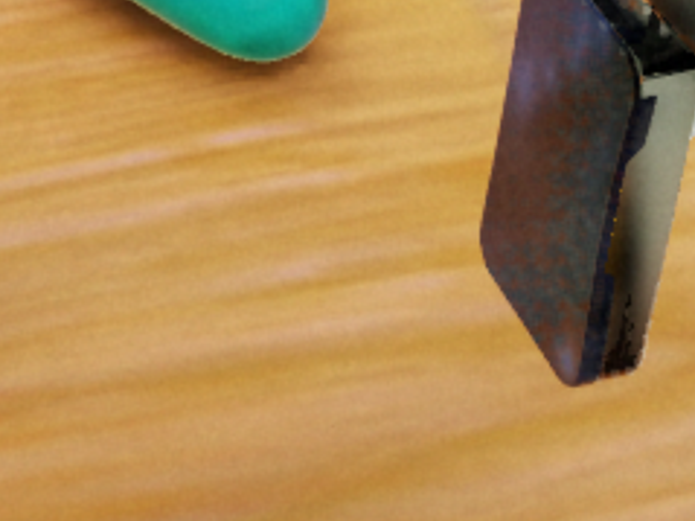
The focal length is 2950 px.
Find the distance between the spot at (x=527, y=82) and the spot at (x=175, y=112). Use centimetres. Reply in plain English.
The spot at (x=175, y=112) lies at a distance from the spot at (x=527, y=82) of about 18.5 cm.

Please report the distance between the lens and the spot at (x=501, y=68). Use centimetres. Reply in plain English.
The spot at (x=501, y=68) is at a depth of 46.6 cm.

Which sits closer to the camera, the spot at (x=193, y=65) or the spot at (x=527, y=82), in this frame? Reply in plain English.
Between the spot at (x=193, y=65) and the spot at (x=527, y=82), the one more in the foreground is the spot at (x=527, y=82).

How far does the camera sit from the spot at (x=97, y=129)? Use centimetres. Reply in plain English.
The z-distance from the camera to the spot at (x=97, y=129) is 44.2 cm.

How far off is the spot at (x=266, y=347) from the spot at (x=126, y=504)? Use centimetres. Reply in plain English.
The segment joining the spot at (x=126, y=504) and the spot at (x=266, y=347) has a length of 3.7 cm.

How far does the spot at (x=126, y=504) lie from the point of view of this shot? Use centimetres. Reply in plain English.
The scene depth at the spot at (x=126, y=504) is 38.3 cm.

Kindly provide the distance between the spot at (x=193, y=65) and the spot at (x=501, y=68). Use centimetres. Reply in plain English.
The distance separating the spot at (x=193, y=65) and the spot at (x=501, y=68) is roughly 4.9 cm.

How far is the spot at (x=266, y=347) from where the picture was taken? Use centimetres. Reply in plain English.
The distance between the camera and the spot at (x=266, y=347) comes out to 40.9 cm.

